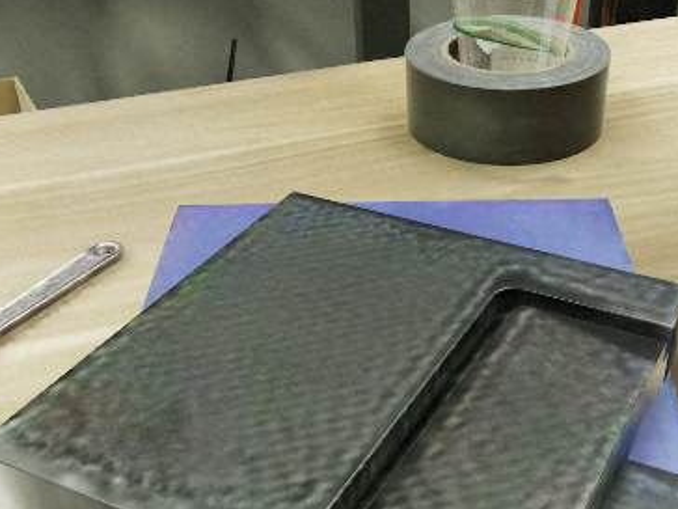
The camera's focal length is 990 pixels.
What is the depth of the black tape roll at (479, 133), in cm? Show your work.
Real span: about 12.2 cm
Edges: (406, 91), (606, 97)
Apparent span = sqrt((606 - 406)^2 + (97 - 91)^2) = 200 px
Depth = focal length * real span / apparent span = 990 * 12.2 / 200 = 60.4 cm
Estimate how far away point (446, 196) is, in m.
0.567
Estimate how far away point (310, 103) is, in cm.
67.4
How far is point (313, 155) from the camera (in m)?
0.611
